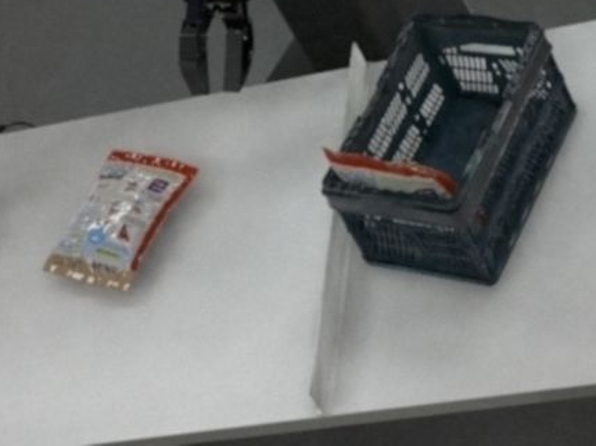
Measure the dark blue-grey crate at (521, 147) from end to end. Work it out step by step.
Physical size ≈ 35.8 cm
Opposite edges: (392, 269), (509, 19)
Apparent size = √((509 - 392)² + (269 - 19)²) = 276 px
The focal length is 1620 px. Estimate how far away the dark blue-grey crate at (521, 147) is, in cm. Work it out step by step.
Depth = focal length × physical size / apparent size = 1620 × 35.8 / 276 = 210.1 cm
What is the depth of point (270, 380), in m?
2.049
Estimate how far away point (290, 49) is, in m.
3.258
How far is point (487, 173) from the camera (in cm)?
198.3
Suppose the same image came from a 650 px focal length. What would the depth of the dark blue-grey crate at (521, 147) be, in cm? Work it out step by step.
Depth = focal length × physical size / apparent size = 650 × 35.8 / 276 = 84.3 cm
